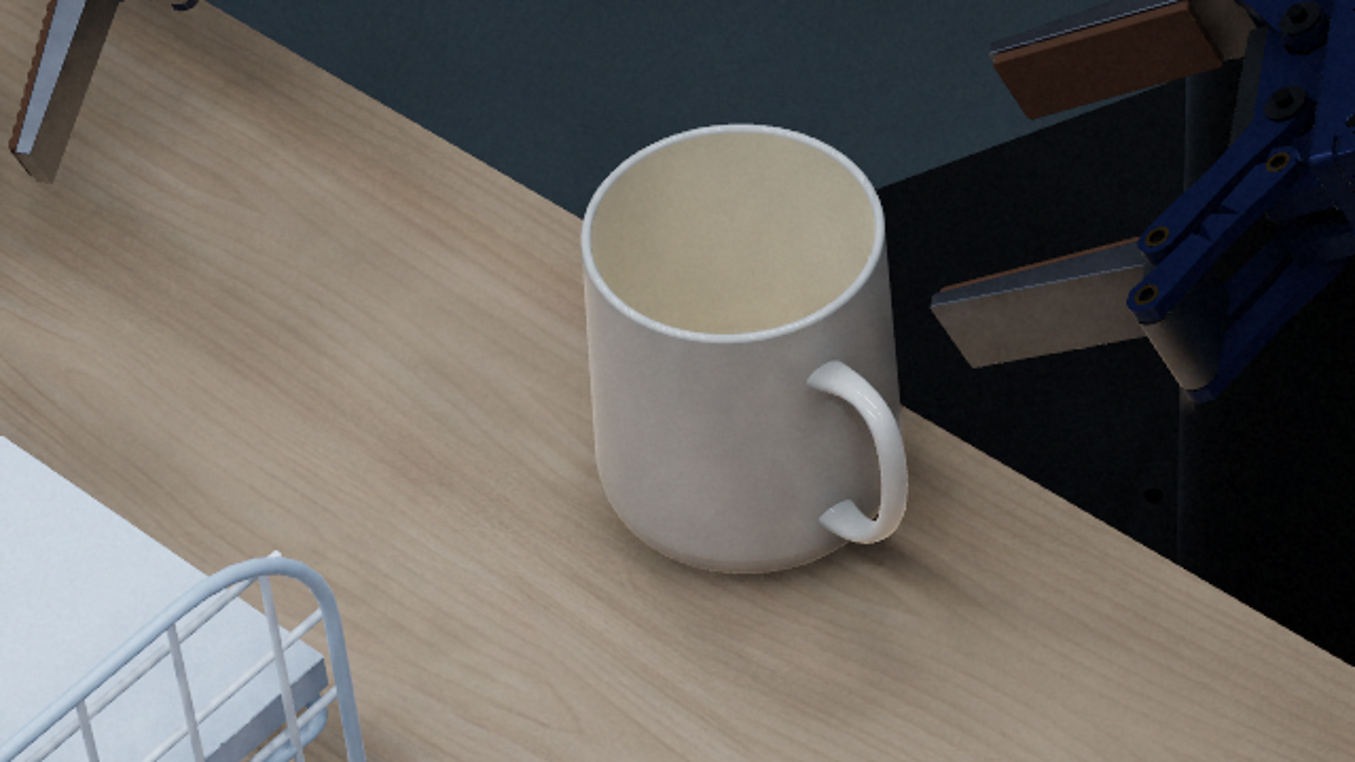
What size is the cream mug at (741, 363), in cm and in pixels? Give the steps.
Actual size ≈ 11.8 cm
Edges: (720, 125), (761, 573)
Size in pixels = sqrt((761 - 720)^2 + (573 - 125)^2) = 450 px
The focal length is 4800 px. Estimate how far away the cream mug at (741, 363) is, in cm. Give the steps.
Distance from the camera = focal length * actual size / size in pixels = 4800 * 11.8 / 450 = 125.9 cm
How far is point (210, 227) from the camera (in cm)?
137.0
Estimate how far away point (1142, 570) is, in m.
1.262
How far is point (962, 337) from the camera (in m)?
1.117
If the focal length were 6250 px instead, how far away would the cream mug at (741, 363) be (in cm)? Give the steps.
Distance from the camera = focal length * actual size / size in pixels = 6250 * 11.8 / 450 = 163.9 cm
